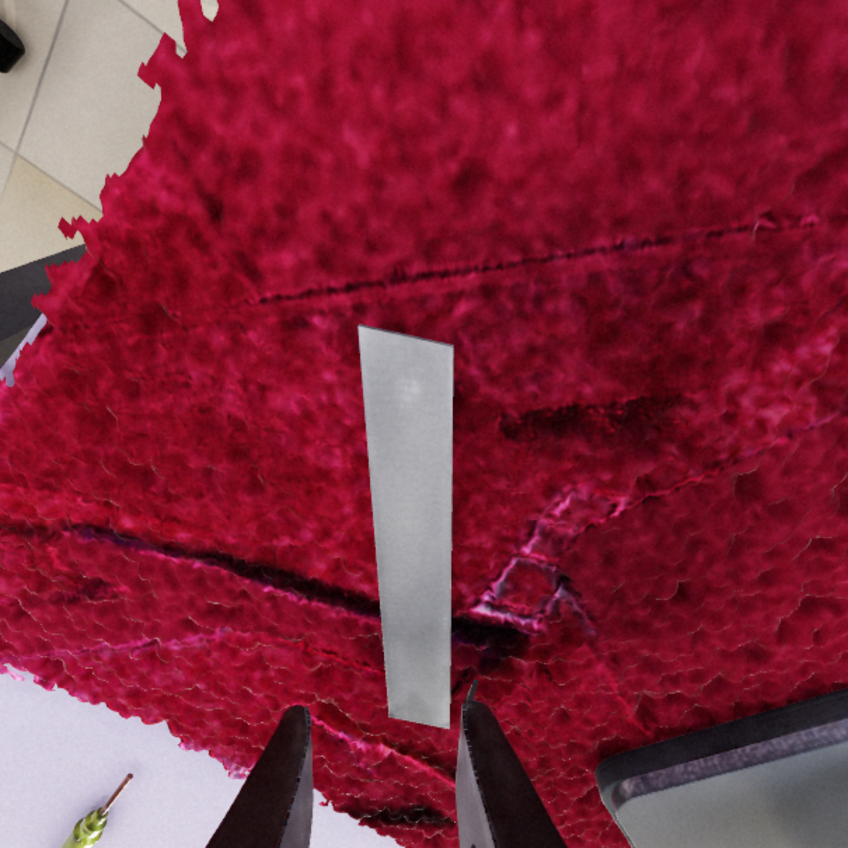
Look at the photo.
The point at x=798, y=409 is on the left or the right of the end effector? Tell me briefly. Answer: Hmm, right.
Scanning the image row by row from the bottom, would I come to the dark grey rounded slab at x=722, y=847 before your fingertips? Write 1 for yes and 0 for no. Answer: 1.
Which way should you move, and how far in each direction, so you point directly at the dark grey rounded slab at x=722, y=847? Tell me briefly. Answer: You'd go 8.7 centimeters right and 7.6 centimeters down.
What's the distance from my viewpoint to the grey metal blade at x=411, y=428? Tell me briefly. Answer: Around 10.7 centimeters.
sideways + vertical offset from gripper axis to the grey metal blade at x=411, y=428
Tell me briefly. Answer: You'd move 0.4 centimeters right and 3.9 centimeters up.
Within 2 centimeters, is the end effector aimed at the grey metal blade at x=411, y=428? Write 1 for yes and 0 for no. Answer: 0
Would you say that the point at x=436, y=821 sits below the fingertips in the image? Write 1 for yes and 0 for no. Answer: 1.
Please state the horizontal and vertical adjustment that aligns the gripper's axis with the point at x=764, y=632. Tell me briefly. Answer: The gripper should go 8.5 centimeters right and 1.3 centimeters down.
